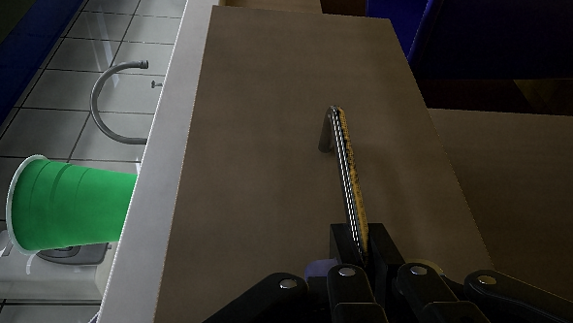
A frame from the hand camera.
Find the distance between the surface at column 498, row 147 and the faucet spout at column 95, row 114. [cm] 97.2 centimetres
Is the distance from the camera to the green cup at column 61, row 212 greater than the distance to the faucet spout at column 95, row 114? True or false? false
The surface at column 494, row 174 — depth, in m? 0.373 metres
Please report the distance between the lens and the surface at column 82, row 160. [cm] 111.5 centimetres
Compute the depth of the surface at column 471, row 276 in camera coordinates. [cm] 11.7 centimetres
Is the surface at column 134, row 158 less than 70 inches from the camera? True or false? true
